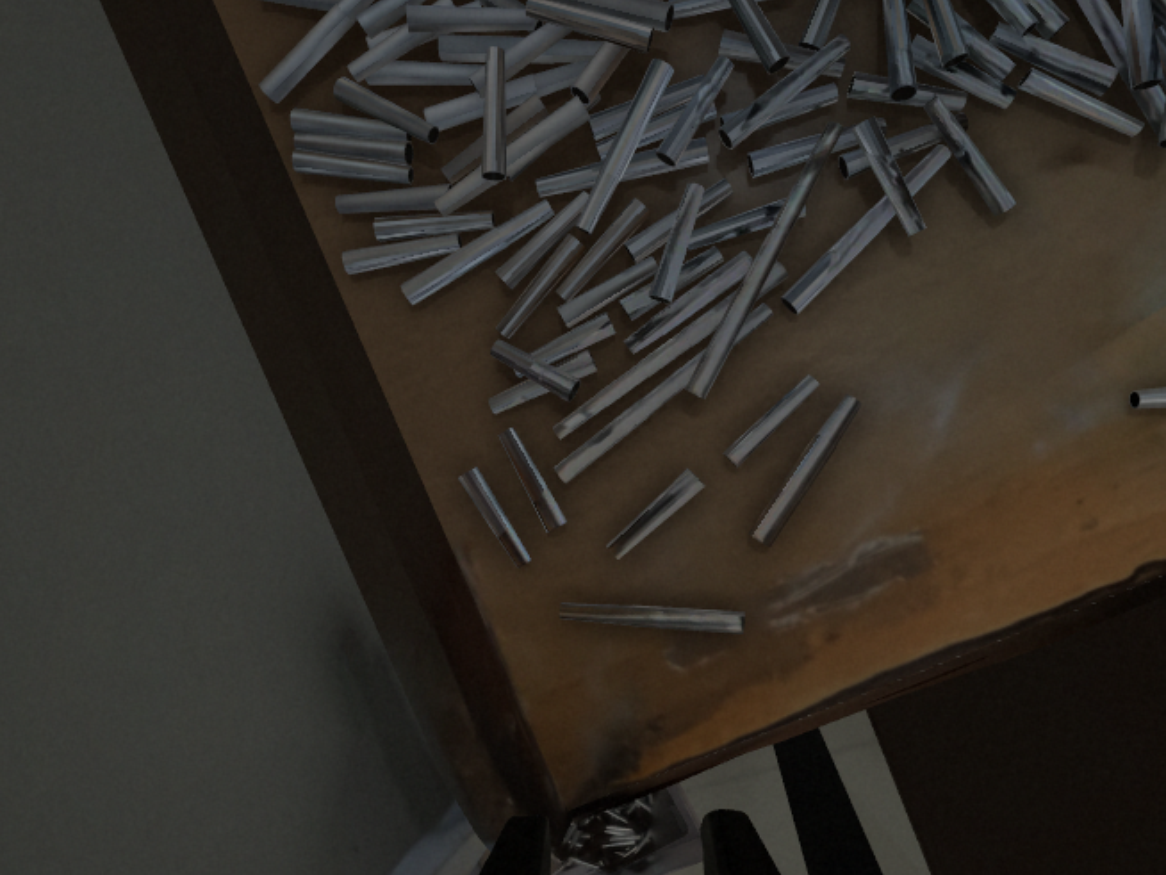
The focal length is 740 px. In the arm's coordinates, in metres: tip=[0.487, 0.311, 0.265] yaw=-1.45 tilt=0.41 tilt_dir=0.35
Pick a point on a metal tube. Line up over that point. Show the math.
Metal tube: pixel (541, 376)
Where the gripper would land: (663, 569)
Offset right in the image ≈ -0.041 m
Offset up in the image ≈ 0.067 m
Image right, in the arm's axes = (cos(yaw), sin(yaw)) = (cos(-1.45), sin(-1.45)) = (0.121, -0.993)
Image up, in the arm's axes = (-sin(yaw), cos(yaw)) = (0.993, 0.121)
Move = offset right × image right + offset up × image up = -0.041 × (0.121, -0.993) + 0.067 × (0.993, 0.121) = (0.062, 0.049) m
New position = tip + move = (0.487, 0.311) + (0.062, 0.049) = (0.549, 0.360) m
Distance to move = √(0.062² + 0.049²) = 0.079 m
Lined up to begin with (within 0.02 m)? 0.079 ≥ 0.02, so no
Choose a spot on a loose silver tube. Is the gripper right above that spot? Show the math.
Loose silver tube: pixel (815, 464)
Where the gripper would land: (663, 569)
Offset right in the image ≈ 0.052 m
Offset up in the image ≈ 0.039 m
Image right, in the arm's axes = (cos(yaw), sin(yaw)) = (cos(-1.45), sin(-1.45)) = (0.121, -0.993)
Image up, in the arm's axes = (-sin(yaw), cos(yaw)) = (0.993, 0.121)
Move = offset right × image right + offset up × image up = 0.052 × (0.121, -0.993) + 0.039 × (0.993, 0.121) = (0.045, -0.047) m
New position = tip + move = (0.487, 0.311) + (0.045, -0.047) = (0.532, 0.264) m
Distance to move = √(0.045² + (-0.047)²) = 0.065 m
Lined up (within 0.02 m)? 0.065 ≥ 0.02, so no
